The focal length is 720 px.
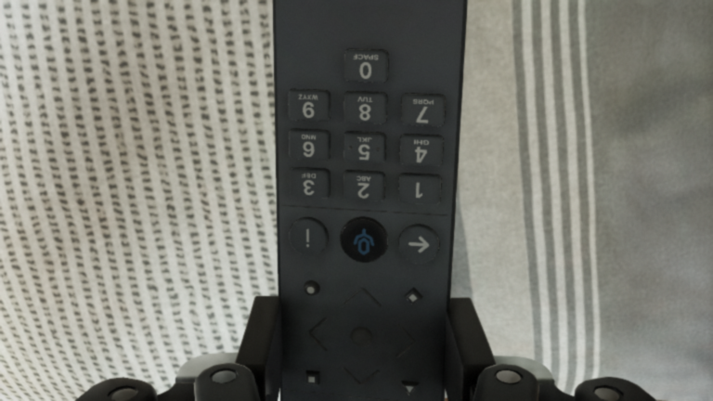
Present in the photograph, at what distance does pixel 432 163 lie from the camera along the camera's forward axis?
0.167 metres

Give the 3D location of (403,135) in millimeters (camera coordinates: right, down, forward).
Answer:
(11, -15, 167)

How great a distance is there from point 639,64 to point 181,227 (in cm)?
18.6

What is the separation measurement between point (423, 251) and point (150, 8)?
0.143 meters

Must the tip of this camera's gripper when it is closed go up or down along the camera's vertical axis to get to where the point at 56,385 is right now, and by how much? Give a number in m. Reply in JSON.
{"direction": "down", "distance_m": 0.050}

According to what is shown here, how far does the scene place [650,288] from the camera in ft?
0.975

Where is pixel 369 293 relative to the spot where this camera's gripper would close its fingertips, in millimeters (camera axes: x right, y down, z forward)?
(1, -11, -11)

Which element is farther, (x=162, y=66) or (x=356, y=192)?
(x=162, y=66)

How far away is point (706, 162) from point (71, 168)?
0.253 metres

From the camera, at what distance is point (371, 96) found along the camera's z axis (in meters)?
0.165

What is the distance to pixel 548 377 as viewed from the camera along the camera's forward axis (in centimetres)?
15.2

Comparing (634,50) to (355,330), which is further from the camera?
(634,50)

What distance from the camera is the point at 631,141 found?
277 millimetres

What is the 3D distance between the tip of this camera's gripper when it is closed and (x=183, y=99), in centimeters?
11.9

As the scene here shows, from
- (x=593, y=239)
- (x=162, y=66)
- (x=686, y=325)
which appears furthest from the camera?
(x=686, y=325)

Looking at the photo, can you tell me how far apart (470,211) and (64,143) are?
157 millimetres

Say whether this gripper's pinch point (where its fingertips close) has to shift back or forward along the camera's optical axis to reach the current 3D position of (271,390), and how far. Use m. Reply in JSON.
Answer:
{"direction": "back", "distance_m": 0.028}

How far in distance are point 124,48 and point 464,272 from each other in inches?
6.04

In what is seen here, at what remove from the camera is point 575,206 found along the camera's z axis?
0.916ft

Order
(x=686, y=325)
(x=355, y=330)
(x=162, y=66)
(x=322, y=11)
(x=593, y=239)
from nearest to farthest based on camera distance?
(x=322, y=11)
(x=355, y=330)
(x=162, y=66)
(x=593, y=239)
(x=686, y=325)

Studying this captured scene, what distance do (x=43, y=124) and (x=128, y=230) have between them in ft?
0.168

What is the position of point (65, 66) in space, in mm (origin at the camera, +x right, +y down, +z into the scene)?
(-107, -49, 265)

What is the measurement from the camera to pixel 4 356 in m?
0.323

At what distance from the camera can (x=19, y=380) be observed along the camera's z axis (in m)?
0.330

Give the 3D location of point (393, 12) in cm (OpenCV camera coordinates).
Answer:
(0.8, -4.2, 16.0)

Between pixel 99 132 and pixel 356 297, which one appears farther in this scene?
pixel 99 132

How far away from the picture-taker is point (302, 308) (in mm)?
185
